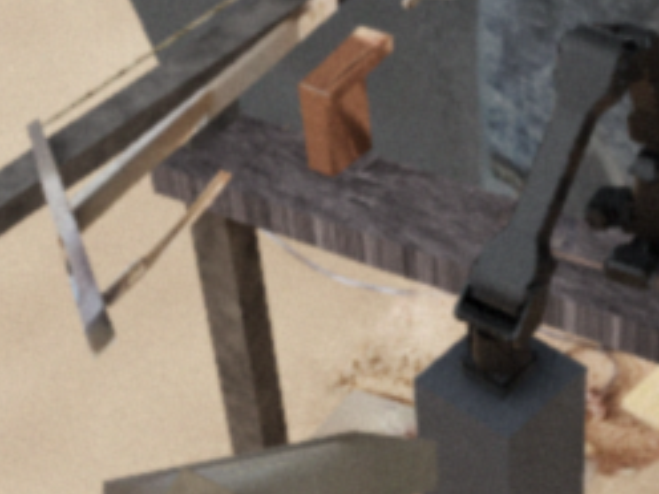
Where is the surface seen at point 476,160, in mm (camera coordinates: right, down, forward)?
(288, -168, 3437)

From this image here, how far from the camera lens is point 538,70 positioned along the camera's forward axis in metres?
3.018

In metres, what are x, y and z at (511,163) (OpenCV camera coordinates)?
(0.348, -0.160, 3.368)

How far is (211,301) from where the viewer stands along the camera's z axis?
2751mm

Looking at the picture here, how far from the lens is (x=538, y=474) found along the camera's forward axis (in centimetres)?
202.1

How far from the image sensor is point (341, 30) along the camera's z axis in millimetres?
3304

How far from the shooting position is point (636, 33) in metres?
1.932

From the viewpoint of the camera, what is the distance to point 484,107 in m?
3.240

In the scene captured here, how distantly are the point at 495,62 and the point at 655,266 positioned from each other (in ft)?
3.259

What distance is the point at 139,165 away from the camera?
2.313m

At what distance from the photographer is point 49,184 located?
2276 millimetres

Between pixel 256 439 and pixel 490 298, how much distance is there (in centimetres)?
111.0

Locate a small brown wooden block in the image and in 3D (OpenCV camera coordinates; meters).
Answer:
(325, 134), at (-0.005, -0.156, 2.441)
